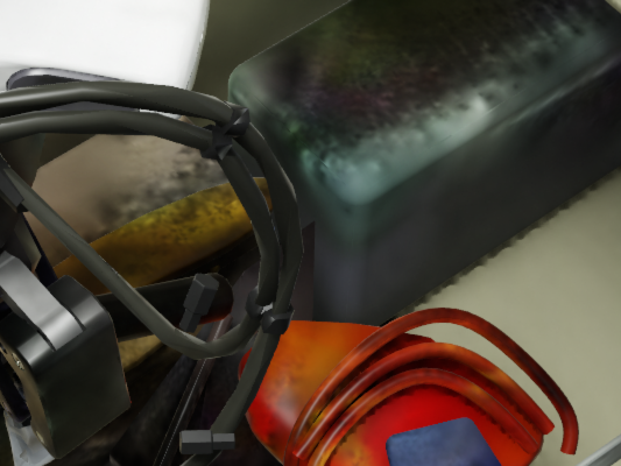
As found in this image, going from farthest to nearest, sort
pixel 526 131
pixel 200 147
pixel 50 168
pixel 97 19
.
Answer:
1. pixel 526 131
2. pixel 50 168
3. pixel 97 19
4. pixel 200 147

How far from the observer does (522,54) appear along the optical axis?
1.006 meters

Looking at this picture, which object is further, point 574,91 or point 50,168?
point 574,91

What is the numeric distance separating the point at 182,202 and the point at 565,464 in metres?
0.203

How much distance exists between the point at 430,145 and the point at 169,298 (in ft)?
0.611

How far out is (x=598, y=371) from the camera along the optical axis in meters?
1.046

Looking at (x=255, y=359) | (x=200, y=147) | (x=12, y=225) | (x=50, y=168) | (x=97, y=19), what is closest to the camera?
(x=200, y=147)

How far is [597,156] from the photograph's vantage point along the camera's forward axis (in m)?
1.081

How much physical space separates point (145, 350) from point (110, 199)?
60 millimetres

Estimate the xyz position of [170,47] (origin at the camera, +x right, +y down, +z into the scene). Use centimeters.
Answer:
(-3.4, -4.5, 60.3)

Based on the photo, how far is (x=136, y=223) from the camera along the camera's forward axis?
929 mm

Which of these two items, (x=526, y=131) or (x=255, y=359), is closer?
(x=255, y=359)

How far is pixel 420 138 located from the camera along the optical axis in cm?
97.7

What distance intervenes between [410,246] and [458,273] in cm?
5.7

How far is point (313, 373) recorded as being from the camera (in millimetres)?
885

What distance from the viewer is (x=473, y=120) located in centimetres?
98.7

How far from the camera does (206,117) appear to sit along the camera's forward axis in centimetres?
48.4

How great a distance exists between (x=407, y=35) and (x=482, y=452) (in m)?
0.204

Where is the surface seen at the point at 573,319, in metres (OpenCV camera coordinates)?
(0.113, 0.037, 1.062)

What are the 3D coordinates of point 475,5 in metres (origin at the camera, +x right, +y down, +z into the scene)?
(0.068, -0.094, 1.022)

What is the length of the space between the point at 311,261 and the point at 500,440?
0.097 metres

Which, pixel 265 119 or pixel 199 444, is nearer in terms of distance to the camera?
pixel 199 444

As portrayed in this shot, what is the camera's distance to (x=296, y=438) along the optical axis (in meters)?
0.873
